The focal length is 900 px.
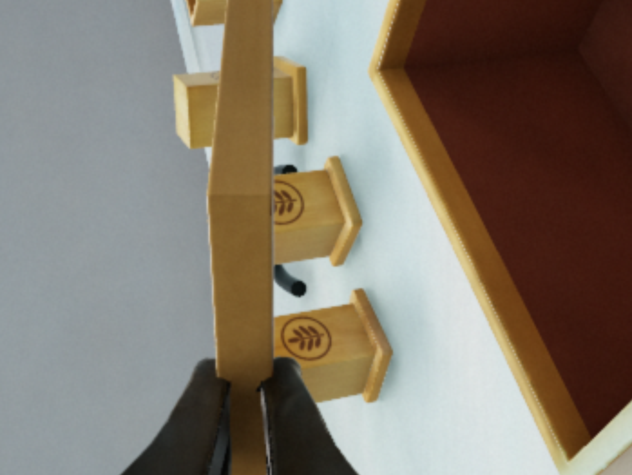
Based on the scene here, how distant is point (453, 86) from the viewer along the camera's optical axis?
314 mm

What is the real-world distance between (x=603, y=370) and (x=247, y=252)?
0.158m

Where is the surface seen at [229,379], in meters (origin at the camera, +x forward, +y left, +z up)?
(0.142, 0.014, -0.023)

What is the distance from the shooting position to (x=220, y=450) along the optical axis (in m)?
0.127

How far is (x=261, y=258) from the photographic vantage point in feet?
0.421

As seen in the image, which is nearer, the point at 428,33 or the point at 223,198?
the point at 223,198

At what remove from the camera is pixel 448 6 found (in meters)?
0.299

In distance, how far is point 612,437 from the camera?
0.706ft

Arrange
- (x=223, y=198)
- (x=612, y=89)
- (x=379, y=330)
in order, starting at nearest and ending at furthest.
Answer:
(x=223, y=198) < (x=612, y=89) < (x=379, y=330)

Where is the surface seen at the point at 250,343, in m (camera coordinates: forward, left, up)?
(0.138, 0.010, -0.016)

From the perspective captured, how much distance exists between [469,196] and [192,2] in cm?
44.6

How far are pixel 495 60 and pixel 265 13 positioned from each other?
0.567 ft

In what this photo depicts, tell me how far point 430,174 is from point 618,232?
61 millimetres

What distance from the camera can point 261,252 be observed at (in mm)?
128

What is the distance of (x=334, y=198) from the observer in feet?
1.898

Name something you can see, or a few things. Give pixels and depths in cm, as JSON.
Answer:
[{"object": "wooden holder", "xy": [299, 82], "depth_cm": 62.6}]

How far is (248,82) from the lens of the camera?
0.487 ft

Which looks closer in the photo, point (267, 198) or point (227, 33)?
point (267, 198)
